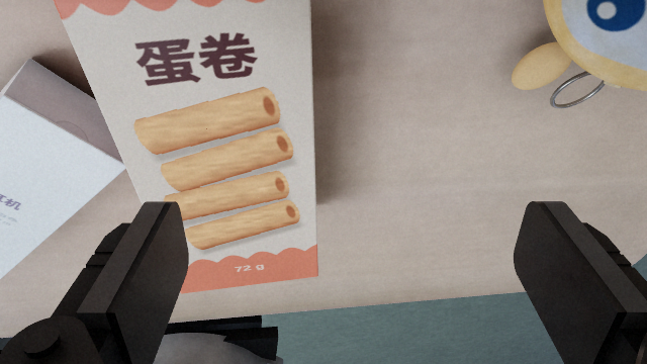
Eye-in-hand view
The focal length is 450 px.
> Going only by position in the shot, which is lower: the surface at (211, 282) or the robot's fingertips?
In the shot, the surface at (211, 282) appears lower than the robot's fingertips.
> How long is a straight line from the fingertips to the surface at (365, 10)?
About 141 mm straight-line.
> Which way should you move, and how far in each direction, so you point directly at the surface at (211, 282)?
72 mm to the left and 116 mm down to line up with the surface at (211, 282).
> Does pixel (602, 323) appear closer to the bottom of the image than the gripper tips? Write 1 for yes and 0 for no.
1.
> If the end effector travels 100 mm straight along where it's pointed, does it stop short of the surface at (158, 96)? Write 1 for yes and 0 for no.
0
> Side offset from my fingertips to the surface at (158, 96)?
Roughly 71 mm to the left for the surface at (158, 96).
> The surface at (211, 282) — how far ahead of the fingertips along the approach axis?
96 mm in the pointing direction.
